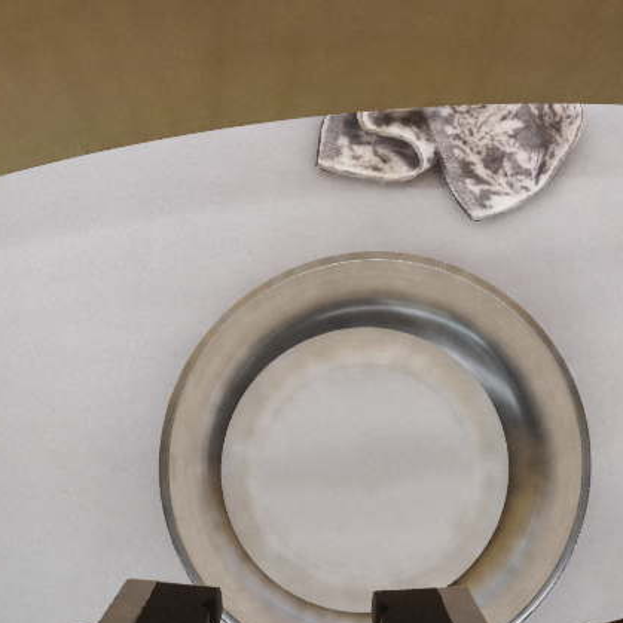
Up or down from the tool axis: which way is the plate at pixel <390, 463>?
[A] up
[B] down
[B] down

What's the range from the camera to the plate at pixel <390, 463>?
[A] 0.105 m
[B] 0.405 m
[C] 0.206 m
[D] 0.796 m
[B] 0.405 m

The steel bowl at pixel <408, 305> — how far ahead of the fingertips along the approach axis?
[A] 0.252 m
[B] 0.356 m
[B] 0.356 m

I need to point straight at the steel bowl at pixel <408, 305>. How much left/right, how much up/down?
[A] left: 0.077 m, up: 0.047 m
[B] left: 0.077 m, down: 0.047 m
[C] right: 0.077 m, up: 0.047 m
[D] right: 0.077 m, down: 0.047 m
[C] right: 0.077 m, up: 0.047 m

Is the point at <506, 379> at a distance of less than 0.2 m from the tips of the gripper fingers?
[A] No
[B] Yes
[A] No

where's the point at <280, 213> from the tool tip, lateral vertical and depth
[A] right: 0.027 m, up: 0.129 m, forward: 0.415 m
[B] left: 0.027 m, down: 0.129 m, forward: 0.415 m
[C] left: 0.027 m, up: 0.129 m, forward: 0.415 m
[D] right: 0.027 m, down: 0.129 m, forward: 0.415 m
[C] left: 0.027 m, up: 0.129 m, forward: 0.415 m

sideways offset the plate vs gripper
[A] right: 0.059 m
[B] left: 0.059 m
[A] right: 0.059 m

